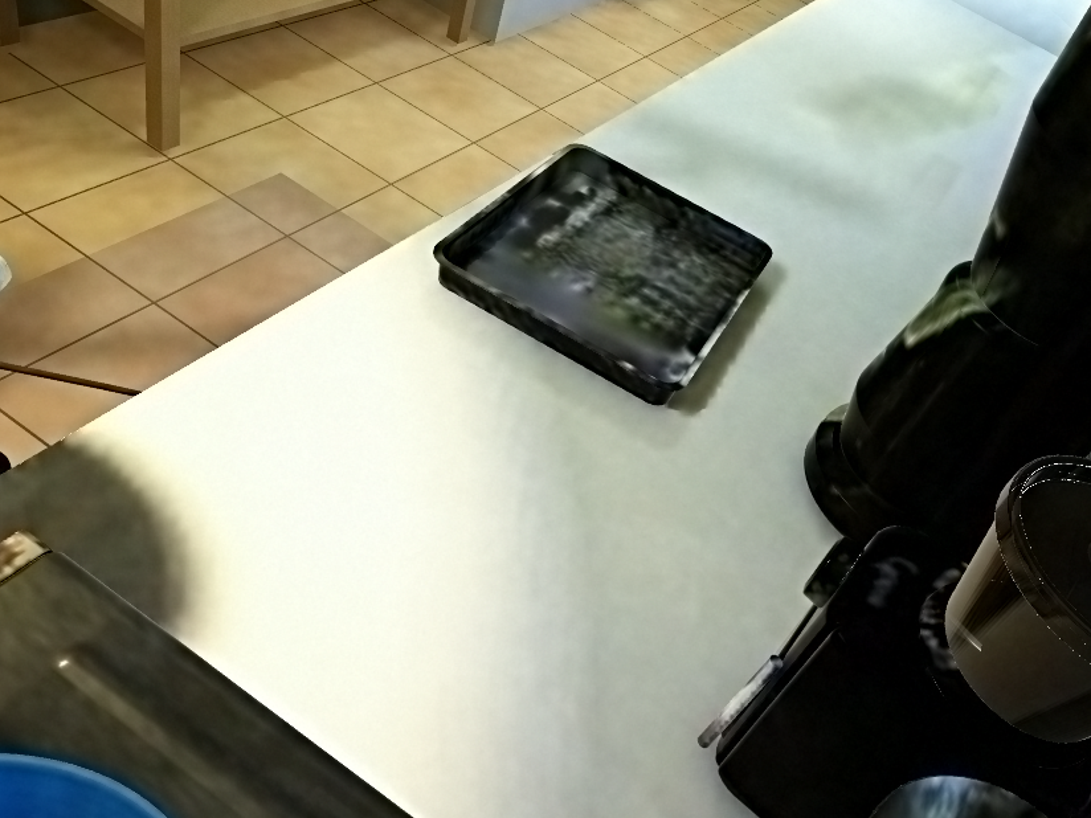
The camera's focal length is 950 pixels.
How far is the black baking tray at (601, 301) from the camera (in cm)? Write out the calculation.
Actual size: about 24.8 cm
Edges: (492, 201), (722, 331)
Size in pixels = sqrt((722 - 492)^2 + (331 - 201)^2) = 264 px
Depth = focal length * actual size / size in pixels = 950 * 24.8 / 264 = 89.2 cm
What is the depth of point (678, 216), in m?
1.00
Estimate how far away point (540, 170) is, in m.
0.95
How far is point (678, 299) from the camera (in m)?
0.91
